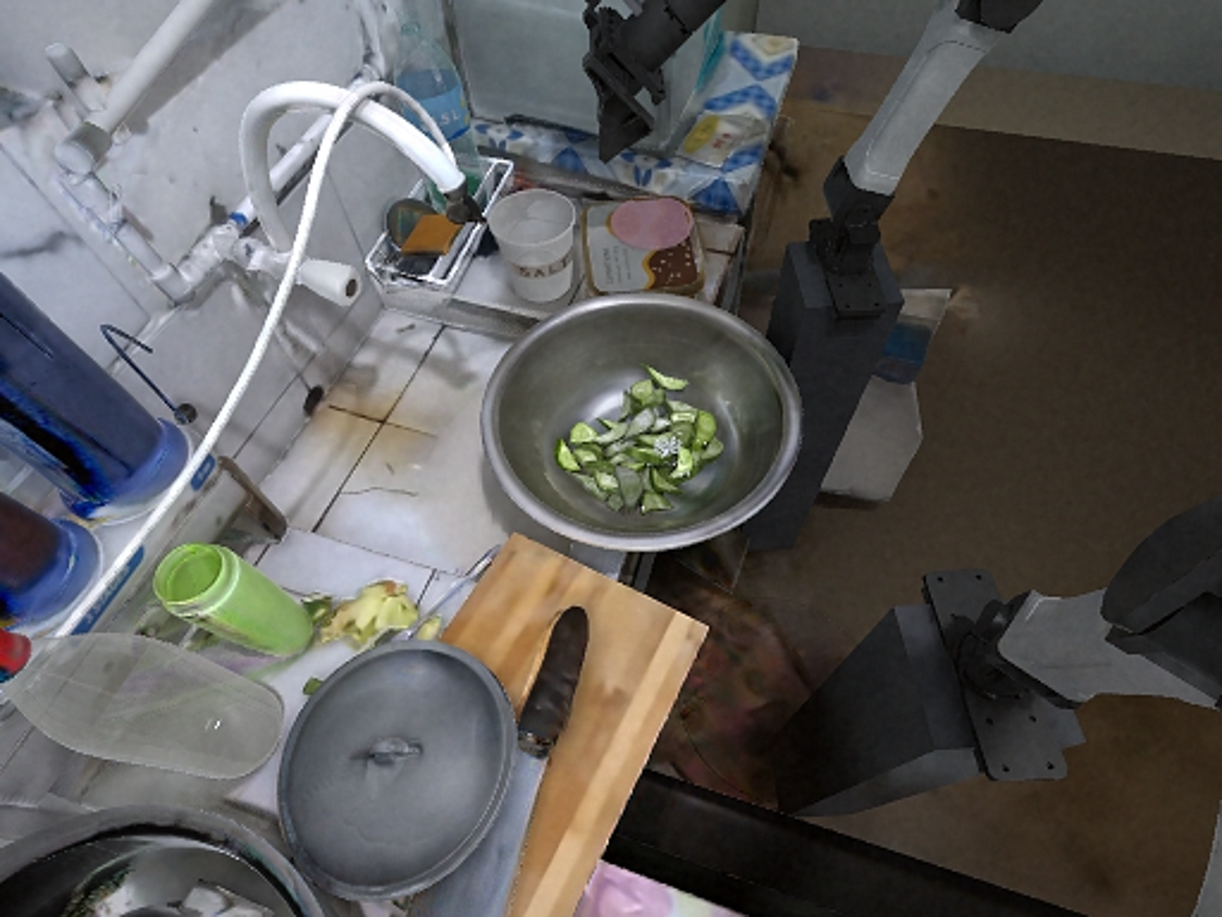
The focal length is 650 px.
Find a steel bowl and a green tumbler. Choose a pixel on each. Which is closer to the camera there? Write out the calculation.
Steel bowl: at (521, 395), depth ≈ 76.7 cm
Green tumbler: at (208, 602), depth ≈ 53.8 cm
Compare the depths: 53.8 < 76.7
Answer: green tumbler
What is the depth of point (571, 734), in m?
0.612
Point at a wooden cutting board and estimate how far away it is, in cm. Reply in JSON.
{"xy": [504, 607], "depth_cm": 68.1}
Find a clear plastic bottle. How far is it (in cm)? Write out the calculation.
Pixel: (180, 710)
Opposite edges: (131, 763), (154, 638)
Span in the image = √((154 - 131)² + (763 - 638)²) = 127 px
Physical span ≈ 9.1 cm
Distance from the camera = focal length × physical span / span in the image = 650 × 9.1 / 127 = 46.6 cm
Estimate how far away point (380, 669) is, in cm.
63.9
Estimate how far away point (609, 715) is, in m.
0.619
